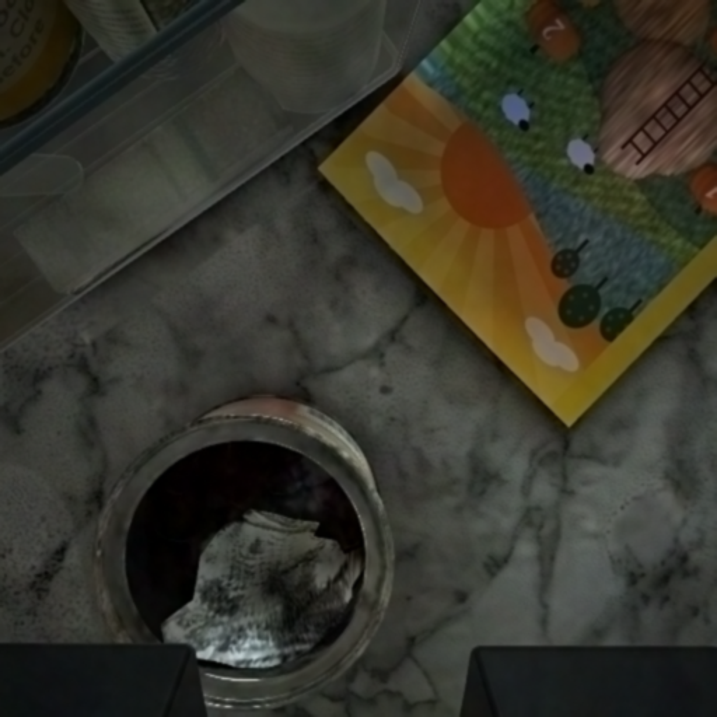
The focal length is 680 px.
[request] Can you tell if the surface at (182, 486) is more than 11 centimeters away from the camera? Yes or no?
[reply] Yes.
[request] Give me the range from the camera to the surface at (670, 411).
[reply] Approx. 26.0 centimeters.
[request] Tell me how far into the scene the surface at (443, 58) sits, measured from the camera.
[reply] Approx. 23.2 centimeters.
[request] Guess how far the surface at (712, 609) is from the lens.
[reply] Approx. 26.4 centimeters.
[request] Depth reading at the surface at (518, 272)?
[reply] Approx. 24.6 centimeters.
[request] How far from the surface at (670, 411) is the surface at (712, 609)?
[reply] Approx. 7.9 centimeters.
